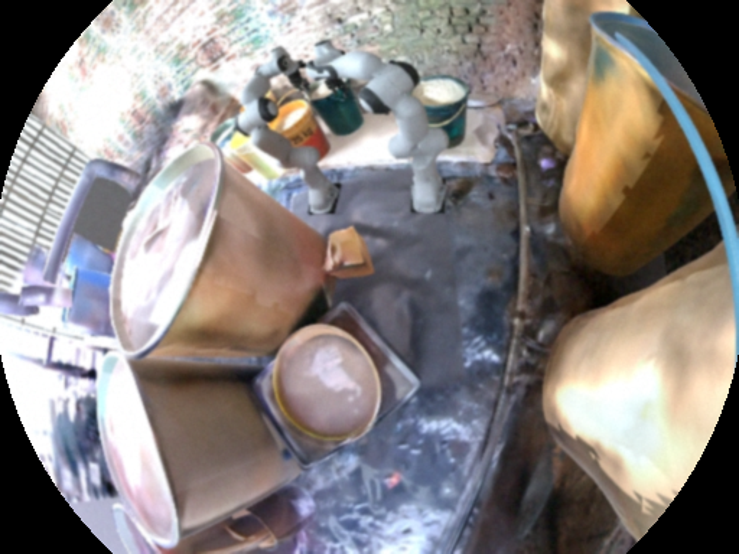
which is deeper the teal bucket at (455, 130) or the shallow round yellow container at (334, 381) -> The teal bucket, by depth.
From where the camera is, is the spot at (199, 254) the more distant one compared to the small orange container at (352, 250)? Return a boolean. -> false
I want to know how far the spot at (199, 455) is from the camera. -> Roughly 56.0 centimeters from the viewpoint.
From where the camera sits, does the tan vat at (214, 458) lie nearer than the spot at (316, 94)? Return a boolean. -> true
